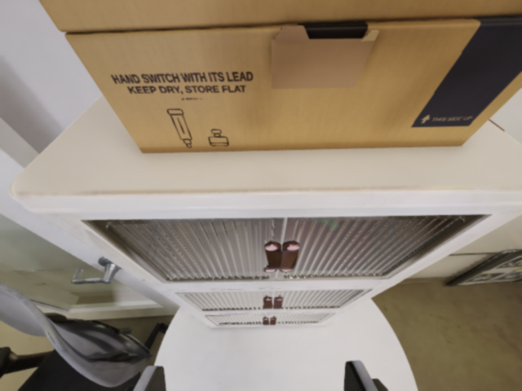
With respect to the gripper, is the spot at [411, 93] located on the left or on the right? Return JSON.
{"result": "right"}

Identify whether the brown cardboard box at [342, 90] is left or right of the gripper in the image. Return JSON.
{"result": "right"}

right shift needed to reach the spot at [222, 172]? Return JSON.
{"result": false}

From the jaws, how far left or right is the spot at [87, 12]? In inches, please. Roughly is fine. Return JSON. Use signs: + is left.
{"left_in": 4}

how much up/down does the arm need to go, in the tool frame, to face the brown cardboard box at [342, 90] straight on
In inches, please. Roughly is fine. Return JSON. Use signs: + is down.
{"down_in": -6}

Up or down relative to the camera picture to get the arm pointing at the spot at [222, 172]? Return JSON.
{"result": "up"}

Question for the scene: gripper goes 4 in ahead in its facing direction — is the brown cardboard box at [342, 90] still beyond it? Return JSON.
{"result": false}

